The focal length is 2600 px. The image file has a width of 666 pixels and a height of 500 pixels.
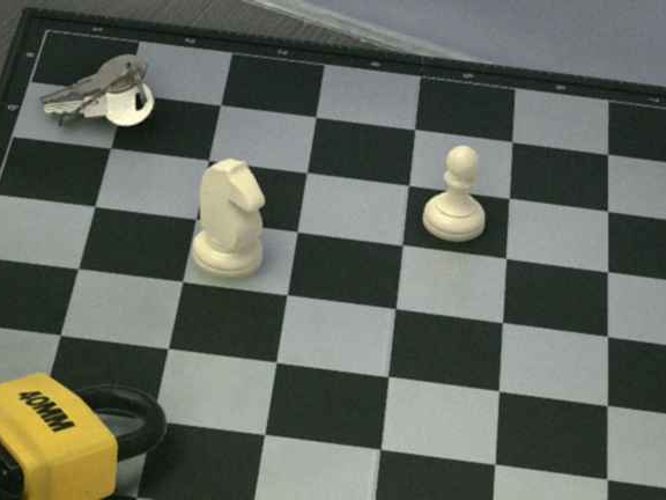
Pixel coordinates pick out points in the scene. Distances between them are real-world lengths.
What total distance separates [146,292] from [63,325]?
0.033 metres

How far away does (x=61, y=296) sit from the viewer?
33.67 inches

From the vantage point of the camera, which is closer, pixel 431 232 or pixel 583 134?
pixel 431 232

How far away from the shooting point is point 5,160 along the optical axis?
913 mm

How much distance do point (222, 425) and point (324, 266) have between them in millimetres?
90

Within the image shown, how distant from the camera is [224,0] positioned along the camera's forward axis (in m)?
1.050

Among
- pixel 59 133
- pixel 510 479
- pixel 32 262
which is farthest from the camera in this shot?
pixel 59 133

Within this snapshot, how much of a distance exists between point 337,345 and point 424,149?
0.392 feet

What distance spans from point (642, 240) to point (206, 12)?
22.6cm

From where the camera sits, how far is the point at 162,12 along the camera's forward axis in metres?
1.039

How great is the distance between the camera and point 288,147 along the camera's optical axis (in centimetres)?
93.5

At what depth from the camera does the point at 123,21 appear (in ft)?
3.248

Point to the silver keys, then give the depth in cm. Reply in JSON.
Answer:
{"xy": [119, 94], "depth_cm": 93.4}

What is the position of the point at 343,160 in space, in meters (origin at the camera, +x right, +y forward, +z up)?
(0.004, 0.932, 0.032)

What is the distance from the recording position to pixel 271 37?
99.2 centimetres

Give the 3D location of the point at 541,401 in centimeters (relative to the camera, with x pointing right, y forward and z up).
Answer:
(6.7, 83.6, -4.9)

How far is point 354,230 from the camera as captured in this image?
2.948ft

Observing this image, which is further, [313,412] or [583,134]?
[583,134]
